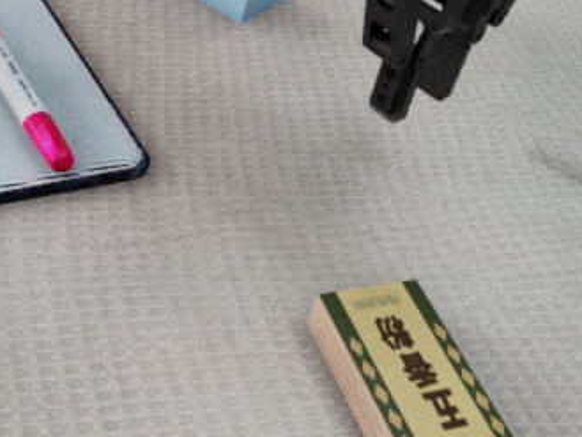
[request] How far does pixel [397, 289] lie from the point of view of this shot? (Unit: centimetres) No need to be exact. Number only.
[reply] 46
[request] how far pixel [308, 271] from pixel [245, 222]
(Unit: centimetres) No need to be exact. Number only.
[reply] 5
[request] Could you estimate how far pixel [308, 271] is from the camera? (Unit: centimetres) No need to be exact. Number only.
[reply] 49
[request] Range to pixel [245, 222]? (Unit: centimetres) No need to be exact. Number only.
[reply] 51
